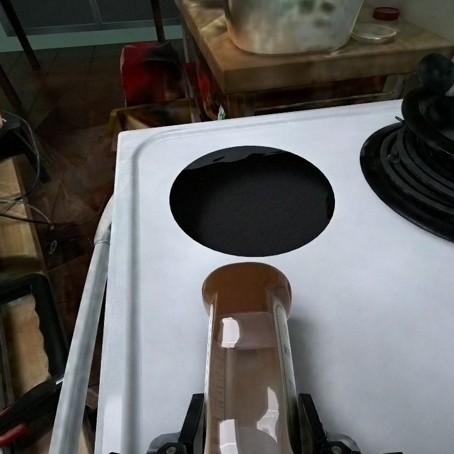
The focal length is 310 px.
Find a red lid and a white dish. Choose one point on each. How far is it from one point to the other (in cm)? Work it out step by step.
Red lid: pixel (386, 13), depth ≈ 76.7 cm
White dish: pixel (369, 32), depth ≈ 69.6 cm
Offset in the image plane ≈ 11.7 cm
Depth offset = 76.7 - 69.6 = 7.1 cm
Straight-line distance = sqrt(offset in the image plane^2 + depth offset^2) = sqrt(11.7^2 + 7.1^2) = 13.7 cm
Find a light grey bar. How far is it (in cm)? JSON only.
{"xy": [99, 268], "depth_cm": 34.6}
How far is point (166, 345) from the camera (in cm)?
22.2
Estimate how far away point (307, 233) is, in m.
0.370
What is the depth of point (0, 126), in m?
0.739
